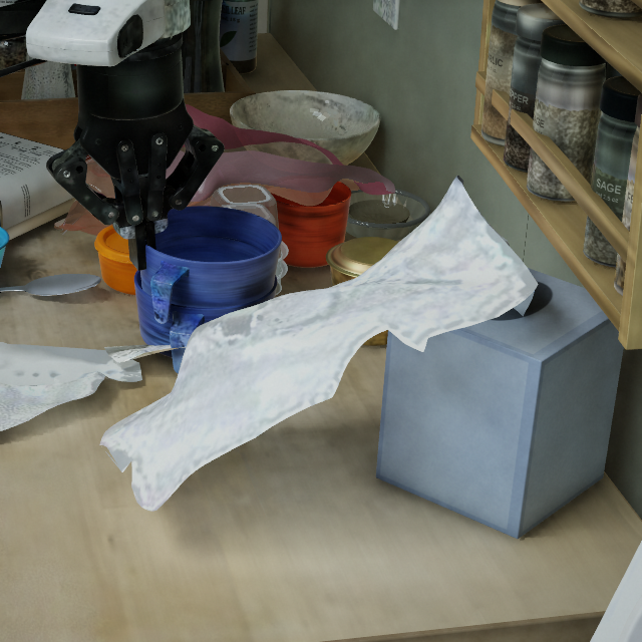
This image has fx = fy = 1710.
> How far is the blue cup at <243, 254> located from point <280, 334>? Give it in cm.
around 29.5 centimeters
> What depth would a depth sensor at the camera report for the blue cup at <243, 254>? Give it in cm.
around 133.2 centimeters
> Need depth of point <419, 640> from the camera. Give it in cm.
around 99.0 centimeters
